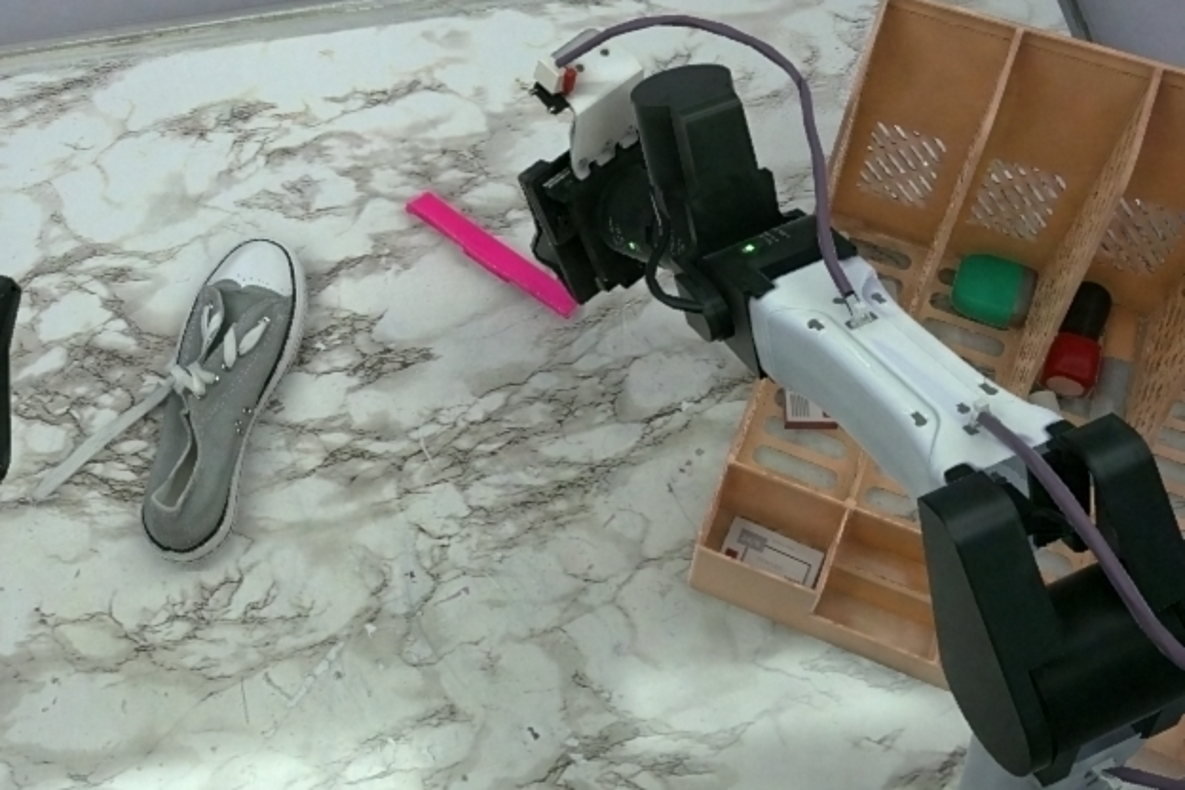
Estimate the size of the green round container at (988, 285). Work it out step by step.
Actual span ~ 5.6 cm
Edges: (955, 279), (1032, 301)
Apparent span = sqrt((1032 - 955)**2 + (301 - 279)**2) = 80 px
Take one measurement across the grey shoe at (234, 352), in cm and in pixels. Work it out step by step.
Actual span ~ 25.9 cm
Edges: (165, 561), (273, 237)
Apparent span = sqrt((273 - 165)**2 + (561 - 237)**2) = 342 px
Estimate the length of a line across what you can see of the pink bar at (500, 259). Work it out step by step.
Actual span ~ 15.7 cm
Edges: (414, 200), (573, 310)
Apparent span = sqrt((573 - 414)**2 + (310 - 200)**2) = 193 px
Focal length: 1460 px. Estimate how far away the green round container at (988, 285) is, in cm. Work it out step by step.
Distance from the camera = focal length * actual span / apparent span = 1460 * 5.6 / 80 = 102.2 cm
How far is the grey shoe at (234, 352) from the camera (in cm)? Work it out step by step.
Distance from the camera = focal length * actual span / apparent span = 1460 * 25.9 / 342 = 110.6 cm
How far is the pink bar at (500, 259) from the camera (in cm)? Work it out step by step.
Distance from the camera = focal length * actual span / apparent span = 1460 * 15.7 / 193 = 118.8 cm
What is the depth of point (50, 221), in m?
1.204
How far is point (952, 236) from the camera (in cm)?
109.7
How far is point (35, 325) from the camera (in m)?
1.156
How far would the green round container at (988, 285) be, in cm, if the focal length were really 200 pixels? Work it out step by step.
Distance from the camera = focal length * actual span / apparent span = 200 * 5.6 / 80 = 14.0 cm
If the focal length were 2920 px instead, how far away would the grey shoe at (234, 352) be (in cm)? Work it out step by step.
Distance from the camera = focal length * actual span / apparent span = 2920 * 25.9 / 342 = 221.1 cm
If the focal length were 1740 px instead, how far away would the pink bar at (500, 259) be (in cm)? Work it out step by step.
Distance from the camera = focal length * actual span / apparent span = 1740 * 15.7 / 193 = 141.5 cm
